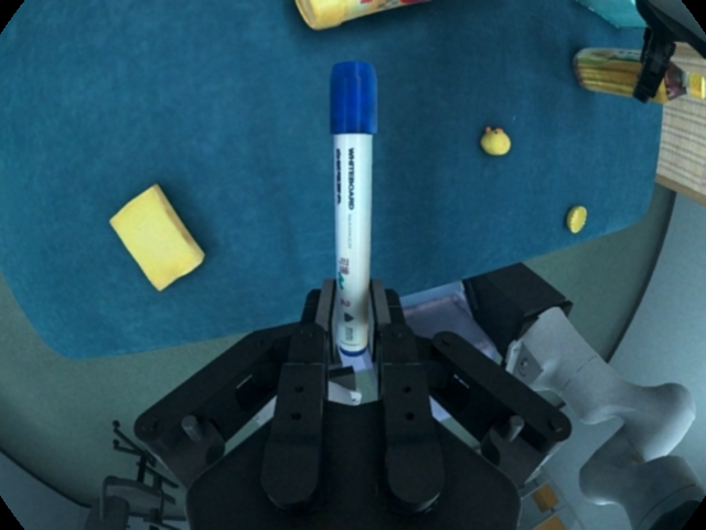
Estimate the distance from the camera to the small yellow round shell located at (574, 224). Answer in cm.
40.2 centimeters
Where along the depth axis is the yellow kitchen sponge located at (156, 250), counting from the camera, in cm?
24.7 centimeters
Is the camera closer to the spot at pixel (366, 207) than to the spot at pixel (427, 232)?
yep
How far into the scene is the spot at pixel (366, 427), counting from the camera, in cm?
6.8 centimeters
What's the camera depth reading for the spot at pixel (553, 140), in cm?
32.1 centimeters
